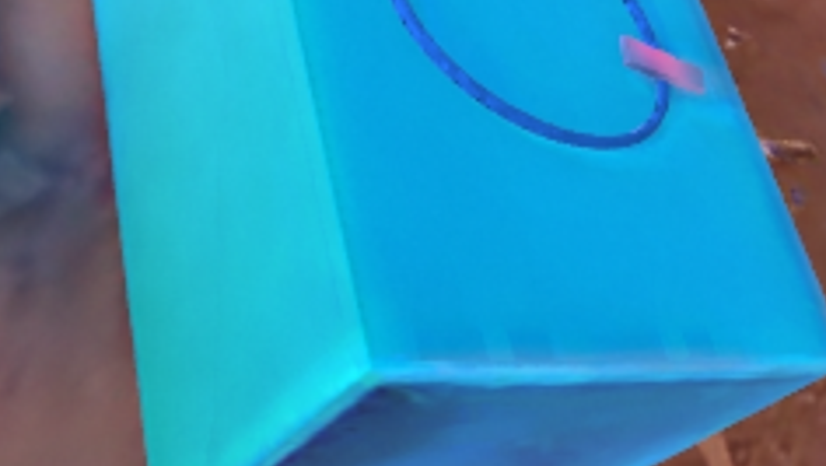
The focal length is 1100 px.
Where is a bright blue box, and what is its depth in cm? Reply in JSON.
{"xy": [281, 225], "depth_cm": 34.1}
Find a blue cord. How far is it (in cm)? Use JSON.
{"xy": [673, 75], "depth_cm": 43.6}
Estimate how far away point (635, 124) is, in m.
0.417
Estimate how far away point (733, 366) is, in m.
0.382
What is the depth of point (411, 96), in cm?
35.6
